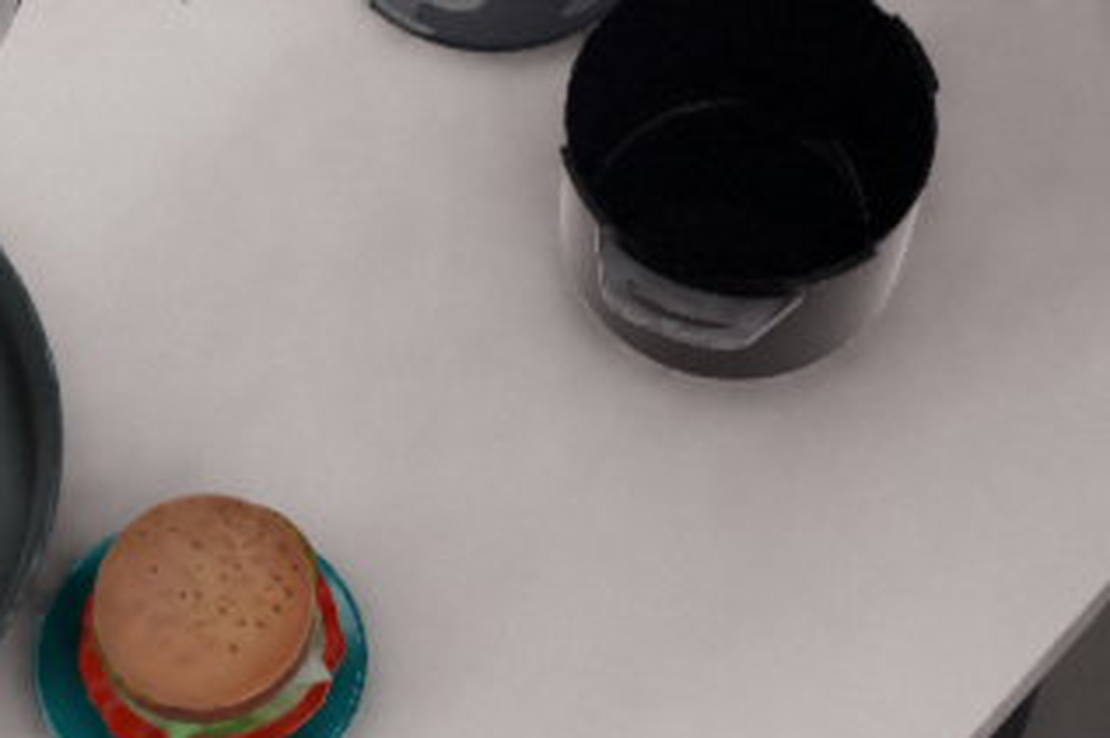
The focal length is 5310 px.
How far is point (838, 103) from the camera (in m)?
1.686
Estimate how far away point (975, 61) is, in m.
1.713
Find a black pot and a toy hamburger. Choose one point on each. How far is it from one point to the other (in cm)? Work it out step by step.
Black pot: at (709, 201), depth: about 169.1 cm
Toy hamburger: at (229, 571), depth: about 156.8 cm
Gap in the image plane: about 19.5 cm
Depth gap = 169.1 - 156.8 = 12.3 cm
Total distance = sqrt(gap in the image plane^2 + depth gap^2) = sqrt(19.5^2 + 12.3^2) = 23.1 cm
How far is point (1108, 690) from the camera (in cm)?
204.5
